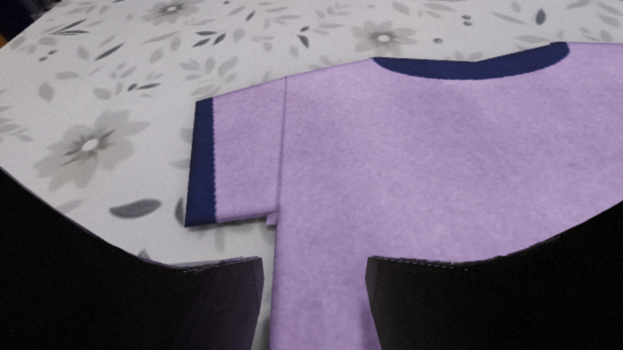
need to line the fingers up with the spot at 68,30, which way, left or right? left
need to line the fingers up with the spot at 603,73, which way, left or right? right
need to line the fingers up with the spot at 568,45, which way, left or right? right
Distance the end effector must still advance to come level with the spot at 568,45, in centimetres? 18.0 centimetres
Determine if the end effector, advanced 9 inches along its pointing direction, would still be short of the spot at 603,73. no
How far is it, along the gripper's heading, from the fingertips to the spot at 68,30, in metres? 0.299 metres
